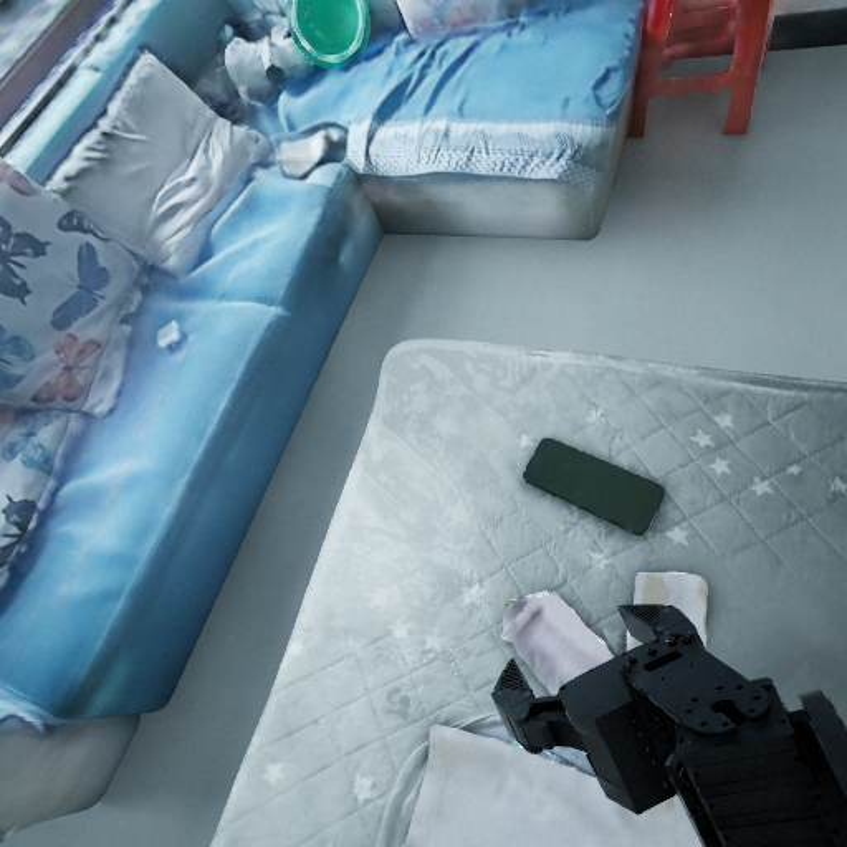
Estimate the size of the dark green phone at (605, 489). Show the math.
Real size ≈ 15.6 cm
Opposite edges: (532, 455), (655, 513)
Size in the image = √((655 - 532)² + (513 - 455)²) = 136 px
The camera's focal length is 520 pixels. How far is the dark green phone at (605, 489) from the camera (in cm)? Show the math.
Depth = focal length × real size / size in the image = 520 × 15.6 / 136 = 59.6 cm
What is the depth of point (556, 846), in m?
0.491
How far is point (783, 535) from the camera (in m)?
0.553
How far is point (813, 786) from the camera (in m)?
0.183
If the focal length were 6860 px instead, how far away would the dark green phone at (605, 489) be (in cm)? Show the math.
Depth = focal length × real size / size in the image = 6860 × 15.6 / 136 = 786.9 cm
